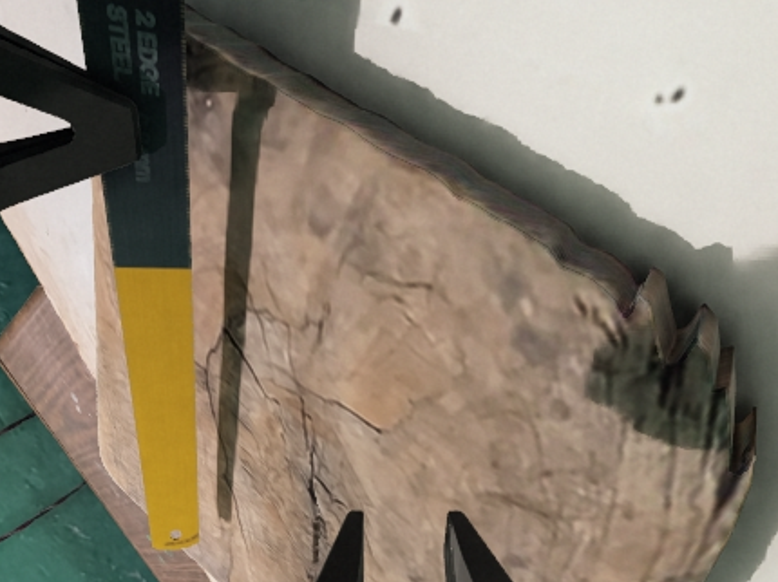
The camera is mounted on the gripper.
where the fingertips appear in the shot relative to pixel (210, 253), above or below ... below
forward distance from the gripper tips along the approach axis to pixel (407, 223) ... 6.3 centimetres
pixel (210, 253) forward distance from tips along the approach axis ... 10.5 centimetres
